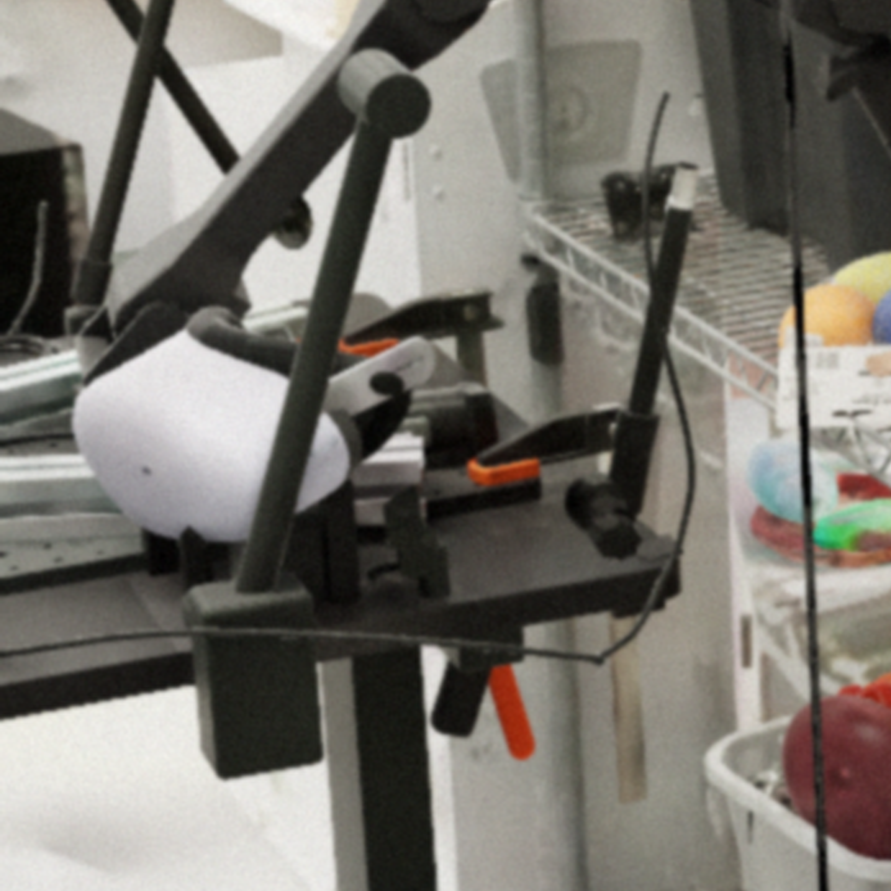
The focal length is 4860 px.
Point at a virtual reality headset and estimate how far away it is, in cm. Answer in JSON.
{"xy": [198, 401], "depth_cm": 267.6}
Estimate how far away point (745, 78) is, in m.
3.50
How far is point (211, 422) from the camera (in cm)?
266.1
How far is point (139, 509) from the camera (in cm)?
271.9
